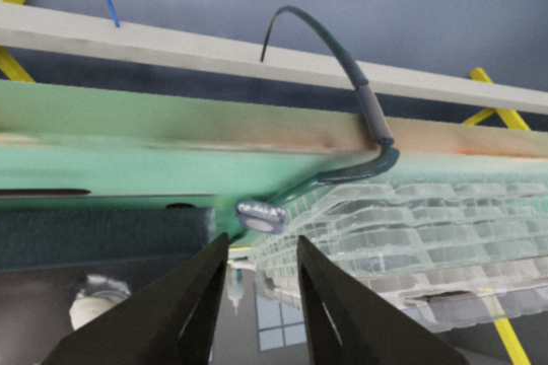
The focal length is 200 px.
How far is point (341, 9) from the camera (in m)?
0.690
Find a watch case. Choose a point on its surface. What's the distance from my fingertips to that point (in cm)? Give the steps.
Where the fingertips would meet: pixel (262, 242), depth ≈ 11.5 cm
Watch case: pixel (260, 211), depth ≈ 13.7 cm
Ahead = object depth − fingertip depth = 13.7 − 11.5 = 2.2 cm
Right of the fingertips ≈ -0.2 cm
Down from the fingertips ≈ -1.4 cm
Straight-line distance = √(ahead² + right² + down²) = √(2.2² + (-0.2)² + (-1.4)²) = 2.6 cm
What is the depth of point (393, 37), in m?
0.792
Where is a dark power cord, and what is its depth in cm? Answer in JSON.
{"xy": [357, 80], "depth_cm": 11.6}
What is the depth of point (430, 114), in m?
1.249
